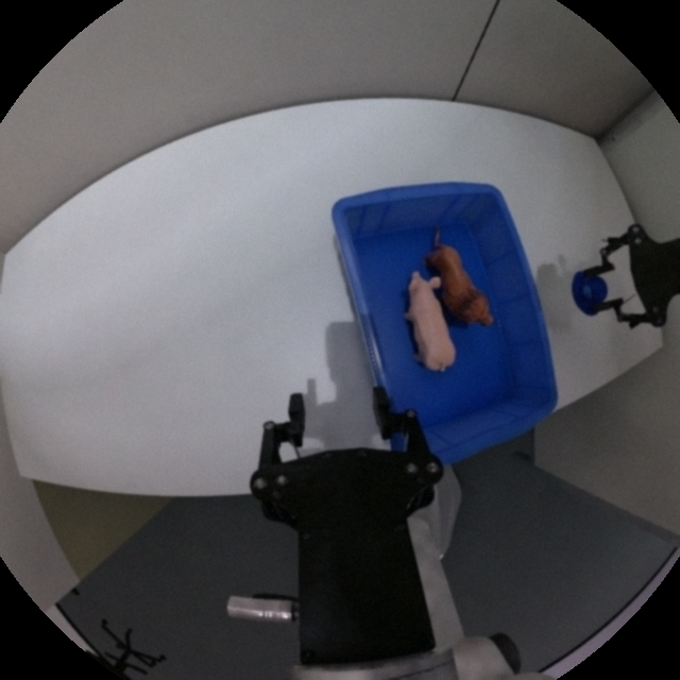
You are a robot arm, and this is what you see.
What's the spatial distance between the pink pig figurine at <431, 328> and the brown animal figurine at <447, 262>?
2.5 inches
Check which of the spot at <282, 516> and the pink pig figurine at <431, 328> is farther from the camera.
the pink pig figurine at <431, 328>
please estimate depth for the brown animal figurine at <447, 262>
9.4 inches
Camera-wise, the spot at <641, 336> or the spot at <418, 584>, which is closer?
the spot at <418, 584>
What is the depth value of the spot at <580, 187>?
12.3 inches
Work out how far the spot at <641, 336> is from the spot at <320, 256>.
23.4 inches
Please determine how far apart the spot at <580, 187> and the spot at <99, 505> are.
52.4 inches
